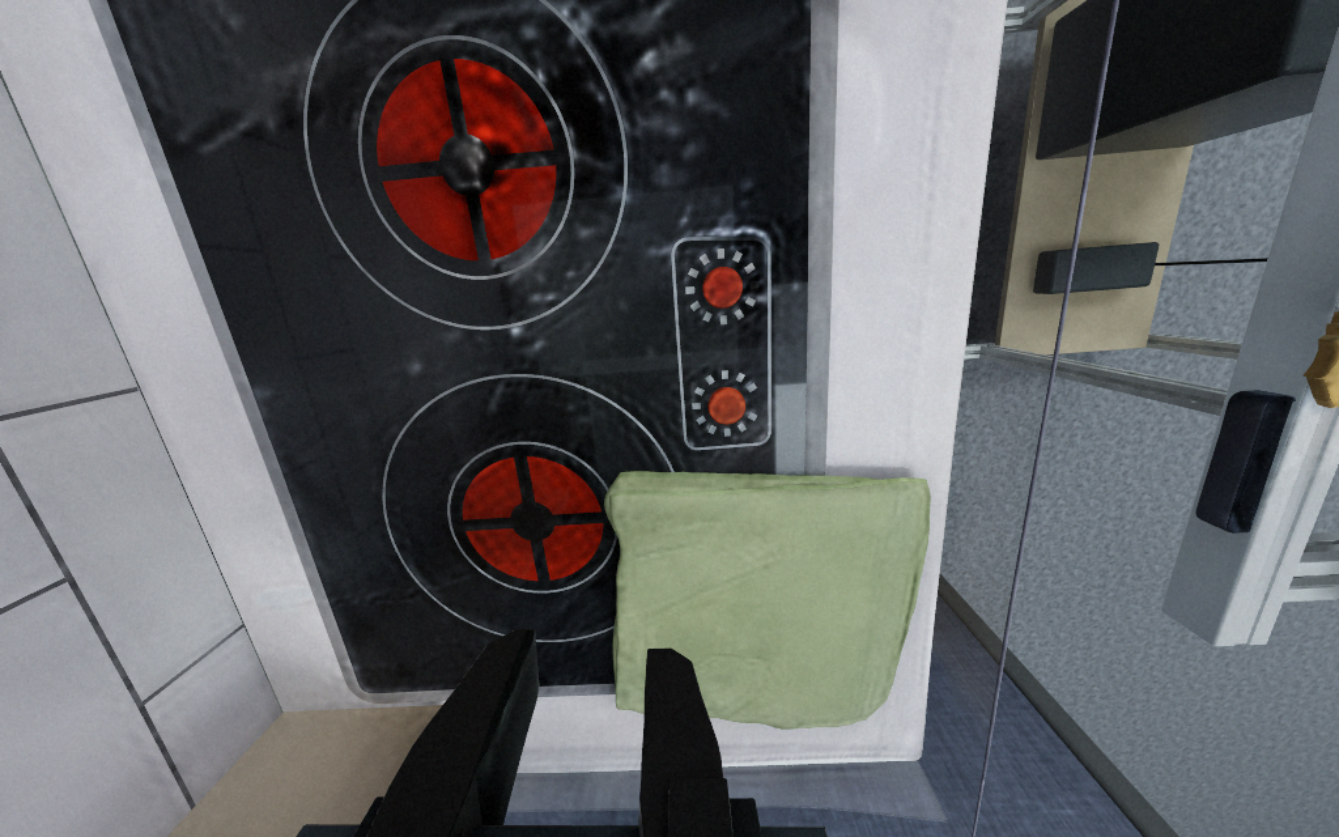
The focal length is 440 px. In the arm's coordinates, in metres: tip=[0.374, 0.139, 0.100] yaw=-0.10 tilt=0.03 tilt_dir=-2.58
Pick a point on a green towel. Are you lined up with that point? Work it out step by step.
Green towel: pixel (829, 607)
Spot straight below the gripper: (616, 577)
Gap right in the picture ≈ 0.078 m
Gap up in the picture ≈ -0.006 m
Picture right, in the arm's axes = (cos(yaw), sin(yaw)) = (cos(-0.10), sin(-0.10)) = (0.995, -0.100)
Picture up, in the arm's axes = (-sin(yaw), cos(yaw)) = (0.100, 0.995)
Move = gap right × picture right + gap up × picture up = 0.078 × (0.995, -0.100) + (-0.006) × (0.100, 0.995) = (0.077, -0.014) m
Goal = tip + move = (0.374, 0.139) + (0.077, -0.014) = (0.451, 0.125) m
Distance to move = √(0.077² + (-0.014)²) = 0.078 m
Lined up (within 0.02 m)? 0.078 ≥ 0.02, so no
